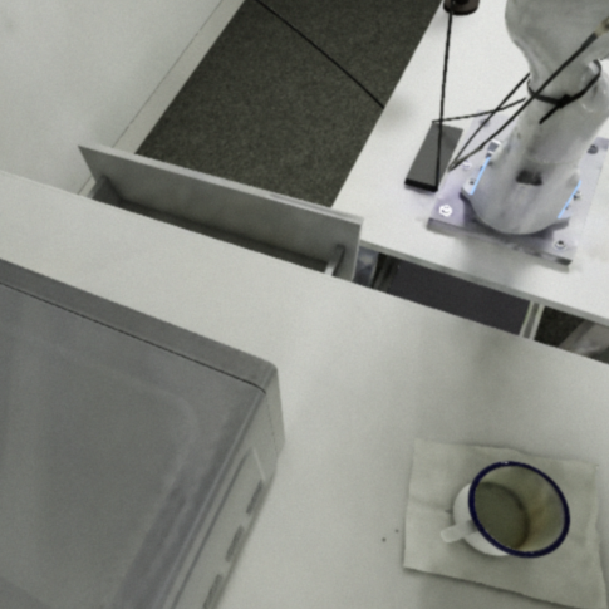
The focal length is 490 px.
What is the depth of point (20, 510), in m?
0.370
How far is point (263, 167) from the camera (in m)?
2.033
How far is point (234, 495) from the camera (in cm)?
41.6
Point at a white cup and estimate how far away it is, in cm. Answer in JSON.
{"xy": [512, 504], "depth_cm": 56.0}
